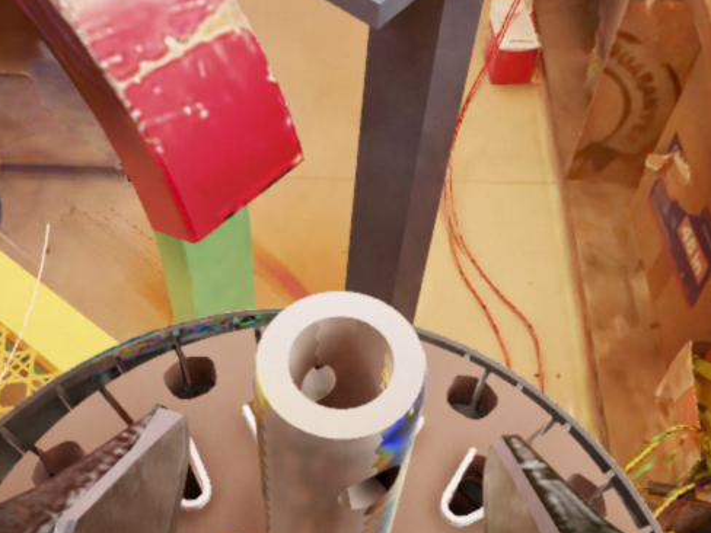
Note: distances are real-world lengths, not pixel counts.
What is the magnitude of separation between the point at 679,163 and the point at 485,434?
2.399ft

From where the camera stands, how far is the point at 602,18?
117.0 centimetres

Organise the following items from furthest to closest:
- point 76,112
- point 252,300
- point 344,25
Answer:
point 344,25 > point 76,112 > point 252,300

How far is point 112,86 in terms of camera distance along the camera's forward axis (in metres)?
0.239

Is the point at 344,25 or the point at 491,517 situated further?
the point at 344,25

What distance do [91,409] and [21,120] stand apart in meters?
1.025

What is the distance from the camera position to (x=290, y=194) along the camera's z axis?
1.074 metres

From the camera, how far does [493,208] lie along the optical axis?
108.0cm

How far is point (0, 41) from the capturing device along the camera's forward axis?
1191 mm

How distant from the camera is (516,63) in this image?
117.6 cm

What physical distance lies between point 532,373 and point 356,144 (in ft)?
1.217

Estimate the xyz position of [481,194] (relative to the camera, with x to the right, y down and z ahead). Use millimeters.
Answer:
(154, -88, 1093)

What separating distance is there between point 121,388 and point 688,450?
26.05 inches

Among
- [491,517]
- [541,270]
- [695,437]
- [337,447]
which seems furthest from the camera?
[541,270]

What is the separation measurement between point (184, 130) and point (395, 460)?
19.0cm

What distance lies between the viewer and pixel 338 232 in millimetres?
1045

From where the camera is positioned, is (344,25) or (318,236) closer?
(318,236)

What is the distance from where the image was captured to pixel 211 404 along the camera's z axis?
0.177 meters

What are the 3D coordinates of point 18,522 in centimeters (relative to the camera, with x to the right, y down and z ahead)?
(-3.6, 2.7, 9.6)

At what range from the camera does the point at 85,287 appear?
0.981m

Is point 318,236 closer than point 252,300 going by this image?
No

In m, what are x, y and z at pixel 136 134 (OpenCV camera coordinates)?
(-0.059, -0.035, 0.245)

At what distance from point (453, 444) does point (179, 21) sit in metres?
0.143
